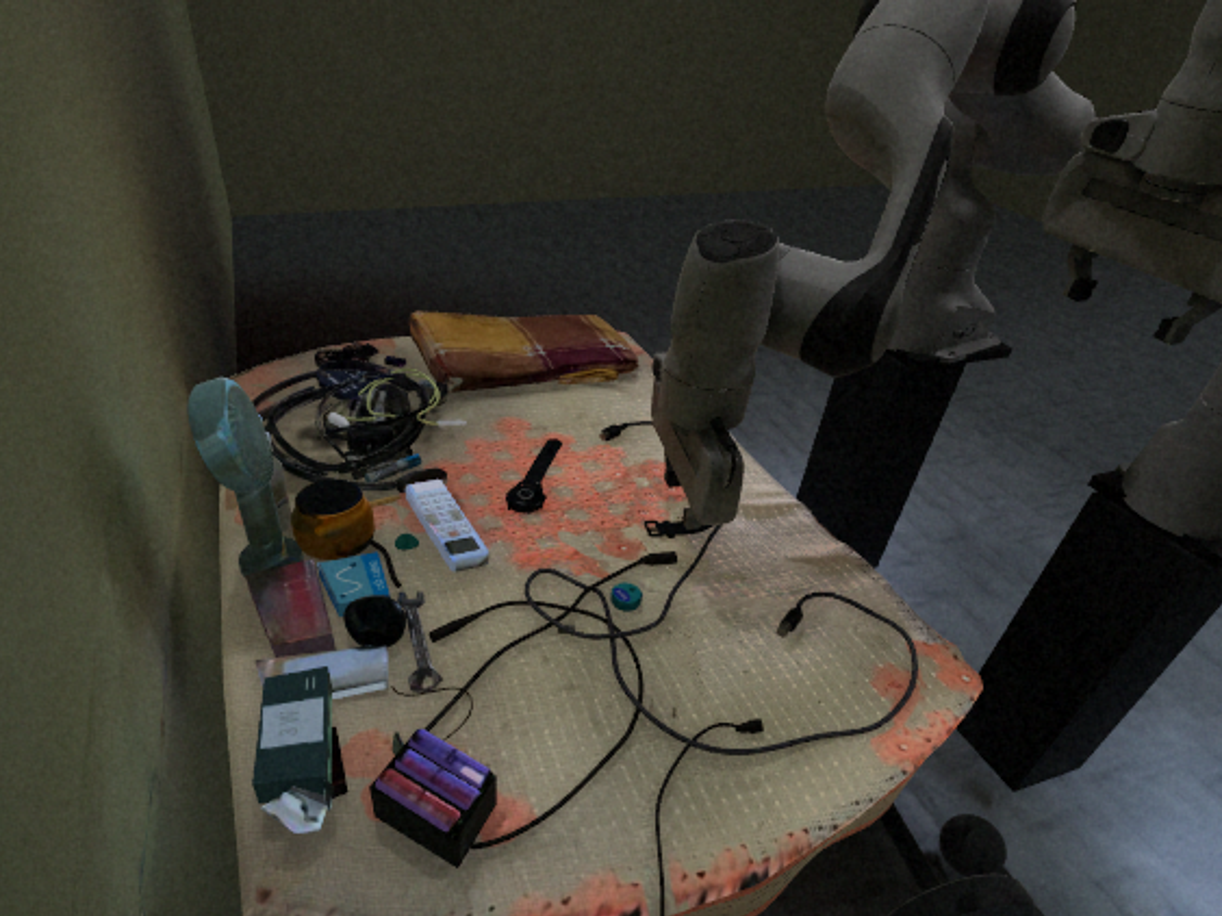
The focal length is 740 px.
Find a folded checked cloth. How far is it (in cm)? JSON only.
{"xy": [465, 359], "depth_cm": 109.0}
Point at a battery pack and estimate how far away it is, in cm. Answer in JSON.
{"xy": [443, 780], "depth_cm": 53.8}
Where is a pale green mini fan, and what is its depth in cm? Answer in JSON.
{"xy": [244, 446], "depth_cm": 65.0}
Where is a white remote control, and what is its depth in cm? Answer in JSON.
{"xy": [428, 495], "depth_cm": 85.0}
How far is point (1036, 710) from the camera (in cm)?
109.0
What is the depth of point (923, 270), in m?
1.171
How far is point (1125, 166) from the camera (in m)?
0.599
